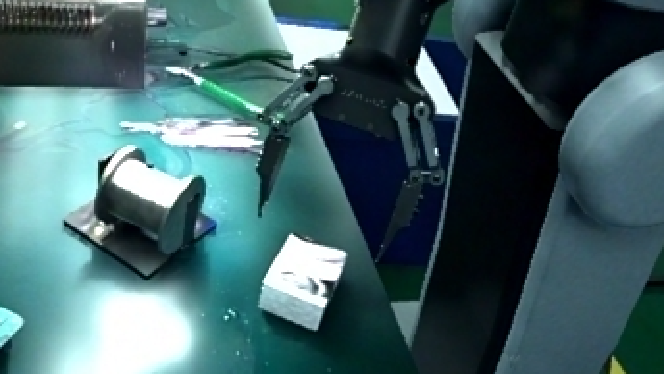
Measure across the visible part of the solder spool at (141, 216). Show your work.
True size ~ 7.3 cm
Edges: (113, 259), (169, 175)
Apparent size = sqrt((169 - 113)**2 + (259 - 175)**2) = 101 px
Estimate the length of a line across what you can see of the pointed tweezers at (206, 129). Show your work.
True size ~ 12.2 cm
Edges: (121, 129), (255, 129)
Apparent size = 255 - 121 = 134 px
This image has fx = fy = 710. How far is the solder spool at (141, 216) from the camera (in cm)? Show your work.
Distance = focal length * true size / apparent size = 710 * 7.3 / 101 = 51.3 cm
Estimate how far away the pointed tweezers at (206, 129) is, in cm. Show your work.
Distance = focal length * true size / apparent size = 710 * 12.2 / 134 = 64.6 cm
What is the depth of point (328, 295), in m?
0.487
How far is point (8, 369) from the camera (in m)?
0.428
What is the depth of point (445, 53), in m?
1.658
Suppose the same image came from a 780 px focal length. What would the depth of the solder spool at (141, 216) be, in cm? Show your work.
Distance = focal length * true size / apparent size = 780 * 7.3 / 101 = 56.4 cm
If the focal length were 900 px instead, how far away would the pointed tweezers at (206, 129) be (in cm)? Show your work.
Distance = focal length * true size / apparent size = 900 * 12.2 / 134 = 81.9 cm
